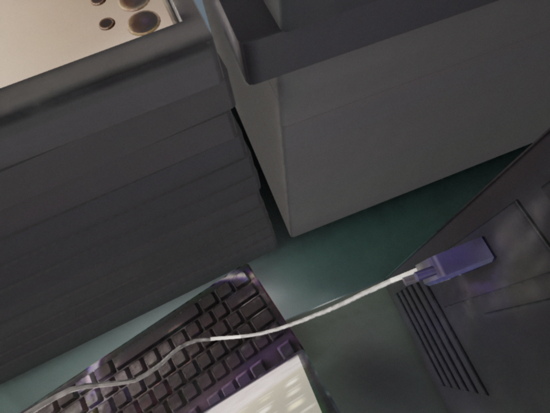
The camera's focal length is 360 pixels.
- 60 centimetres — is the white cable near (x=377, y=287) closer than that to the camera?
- Yes
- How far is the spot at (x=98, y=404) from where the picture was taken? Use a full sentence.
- Looking through the camera, the spot at (x=98, y=404) is about 41.0 centimetres away.
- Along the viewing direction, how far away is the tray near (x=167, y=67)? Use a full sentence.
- Along the camera's viewing axis, the tray near (x=167, y=67) is 18.7 centimetres out.
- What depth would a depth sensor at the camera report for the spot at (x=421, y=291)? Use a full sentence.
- From the lens, the spot at (x=421, y=291) is about 36.2 centimetres away.
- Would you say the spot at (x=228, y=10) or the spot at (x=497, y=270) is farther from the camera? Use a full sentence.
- In this photo, of the spot at (x=228, y=10) and the spot at (x=497, y=270), the more distant one is the spot at (x=497, y=270).
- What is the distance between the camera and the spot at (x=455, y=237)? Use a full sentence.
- The spot at (x=455, y=237) sits 26.7 centimetres from the camera.
